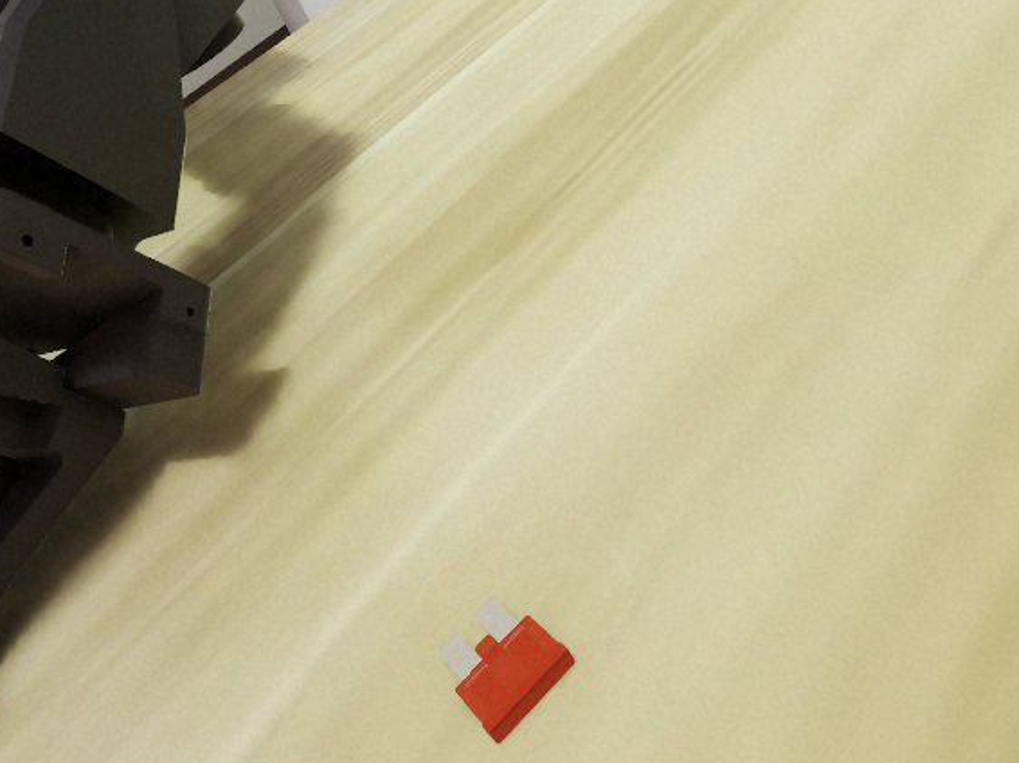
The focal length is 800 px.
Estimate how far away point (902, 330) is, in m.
0.153
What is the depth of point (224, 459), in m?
0.213
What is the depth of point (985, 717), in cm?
10.2
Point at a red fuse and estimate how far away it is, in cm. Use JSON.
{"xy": [519, 684], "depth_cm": 12.6}
